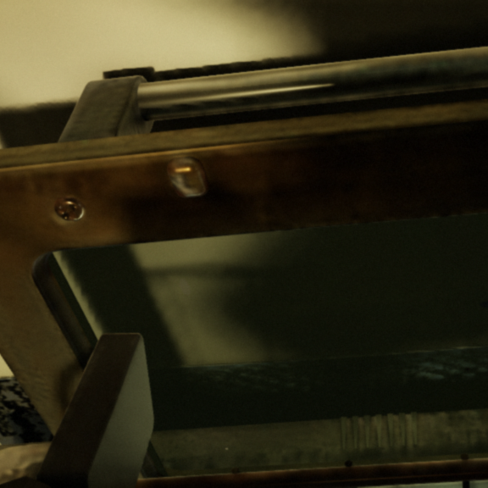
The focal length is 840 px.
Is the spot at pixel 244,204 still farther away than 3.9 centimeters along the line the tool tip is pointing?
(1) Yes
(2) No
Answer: (1) Yes
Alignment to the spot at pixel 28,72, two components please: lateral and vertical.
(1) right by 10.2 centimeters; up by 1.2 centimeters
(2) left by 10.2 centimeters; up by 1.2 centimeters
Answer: (2) left by 10.2 centimeters; up by 1.2 centimeters
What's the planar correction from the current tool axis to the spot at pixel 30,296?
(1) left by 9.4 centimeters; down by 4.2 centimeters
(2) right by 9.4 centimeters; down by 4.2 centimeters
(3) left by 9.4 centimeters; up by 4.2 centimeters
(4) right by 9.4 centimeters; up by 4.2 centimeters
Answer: (1) left by 9.4 centimeters; down by 4.2 centimeters
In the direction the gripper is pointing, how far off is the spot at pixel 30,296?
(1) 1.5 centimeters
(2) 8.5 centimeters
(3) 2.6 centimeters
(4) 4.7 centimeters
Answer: (2) 8.5 centimeters
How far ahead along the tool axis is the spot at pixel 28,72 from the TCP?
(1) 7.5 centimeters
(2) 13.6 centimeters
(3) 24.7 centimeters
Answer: (2) 13.6 centimeters
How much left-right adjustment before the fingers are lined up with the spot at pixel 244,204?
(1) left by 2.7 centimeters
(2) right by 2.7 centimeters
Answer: (1) left by 2.7 centimeters
